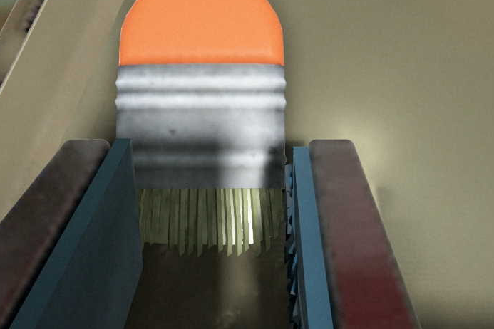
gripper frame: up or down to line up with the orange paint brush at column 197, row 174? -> down
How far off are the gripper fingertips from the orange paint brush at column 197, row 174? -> 4.1 cm
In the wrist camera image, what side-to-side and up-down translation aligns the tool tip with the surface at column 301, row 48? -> right by 1.5 cm; up by 0.5 cm
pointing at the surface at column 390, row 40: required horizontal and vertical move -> right by 3.6 cm; up by 0.6 cm
